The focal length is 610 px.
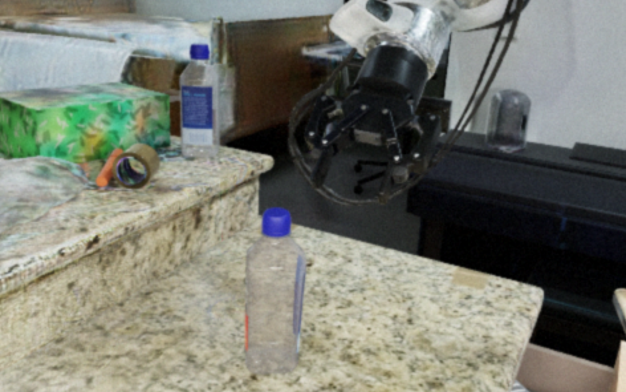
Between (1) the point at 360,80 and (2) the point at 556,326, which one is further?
(2) the point at 556,326

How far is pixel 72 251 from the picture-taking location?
684mm

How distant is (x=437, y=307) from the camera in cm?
82.5

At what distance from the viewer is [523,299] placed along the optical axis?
859mm

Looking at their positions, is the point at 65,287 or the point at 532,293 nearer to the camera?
the point at 65,287

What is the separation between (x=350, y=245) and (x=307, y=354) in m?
0.32

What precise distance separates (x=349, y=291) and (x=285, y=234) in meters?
0.26

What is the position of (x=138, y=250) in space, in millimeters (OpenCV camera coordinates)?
(-231, 72, 807)

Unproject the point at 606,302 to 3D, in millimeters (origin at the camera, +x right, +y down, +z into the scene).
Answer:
(781, 282, 1625)

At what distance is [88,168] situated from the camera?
3.067ft

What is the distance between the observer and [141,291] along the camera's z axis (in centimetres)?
82.3

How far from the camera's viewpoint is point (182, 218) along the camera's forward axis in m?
0.88

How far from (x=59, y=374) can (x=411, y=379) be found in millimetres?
381

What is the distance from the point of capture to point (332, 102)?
686 mm

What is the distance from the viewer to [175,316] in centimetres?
76.8

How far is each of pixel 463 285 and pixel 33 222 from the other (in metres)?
0.58

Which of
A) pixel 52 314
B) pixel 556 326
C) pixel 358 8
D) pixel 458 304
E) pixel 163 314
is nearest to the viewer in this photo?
pixel 358 8
